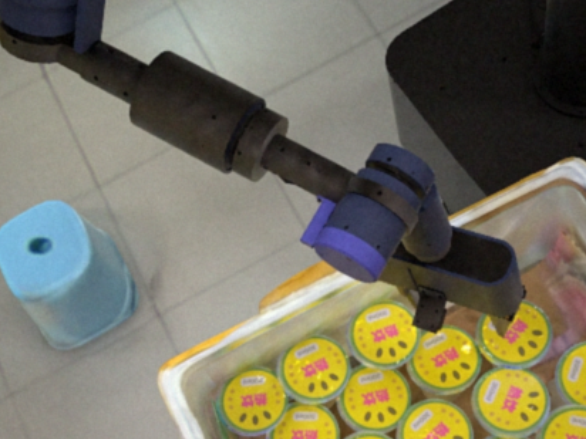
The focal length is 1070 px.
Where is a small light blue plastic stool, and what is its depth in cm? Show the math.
Location: (37, 252)
Opposite edges: (29, 208), (101, 334)
Size in pixels = sqrt((101 - 29)^2 + (334 - 208)^2) = 145 px
Actual size: about 33.6 cm
Distance from the camera = focal length * actual size / size in pixels = 1070 * 33.6 / 145 = 247.9 cm
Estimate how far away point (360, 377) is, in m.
1.356
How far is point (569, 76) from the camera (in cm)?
185.5
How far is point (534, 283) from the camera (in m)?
1.461
